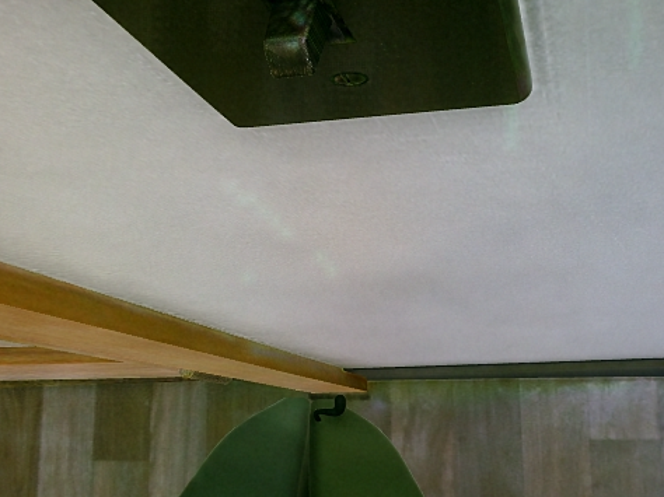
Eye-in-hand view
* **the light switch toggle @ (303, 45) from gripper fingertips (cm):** 6.9
